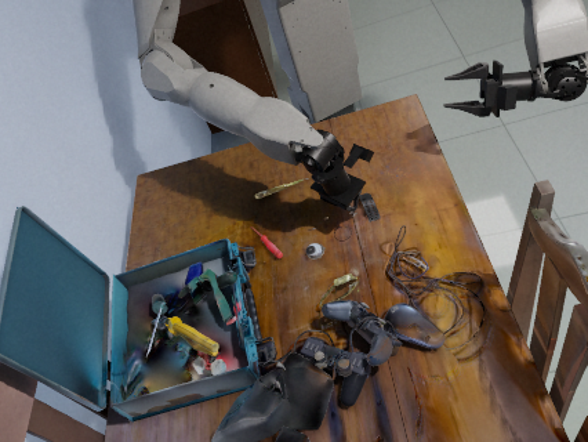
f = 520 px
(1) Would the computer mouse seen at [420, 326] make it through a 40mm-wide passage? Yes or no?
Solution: no
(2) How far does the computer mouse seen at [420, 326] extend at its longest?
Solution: 107mm
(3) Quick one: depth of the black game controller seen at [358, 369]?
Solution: 923mm
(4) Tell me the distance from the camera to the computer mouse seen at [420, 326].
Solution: 942mm
